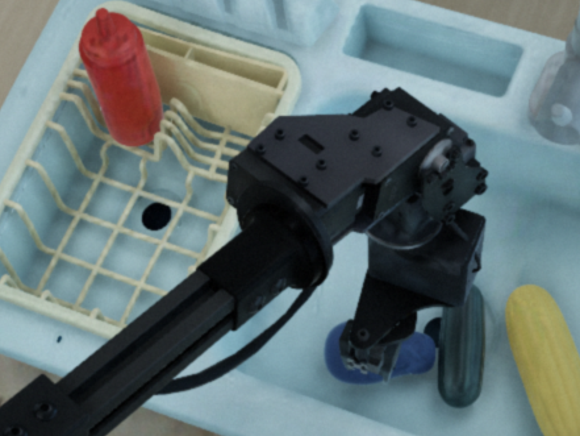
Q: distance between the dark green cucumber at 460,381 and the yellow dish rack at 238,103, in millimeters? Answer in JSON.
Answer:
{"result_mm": 196}
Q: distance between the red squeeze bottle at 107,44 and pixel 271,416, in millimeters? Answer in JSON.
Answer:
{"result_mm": 208}
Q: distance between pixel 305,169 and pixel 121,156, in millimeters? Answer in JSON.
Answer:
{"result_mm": 302}
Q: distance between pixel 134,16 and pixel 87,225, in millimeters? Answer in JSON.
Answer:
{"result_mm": 120}
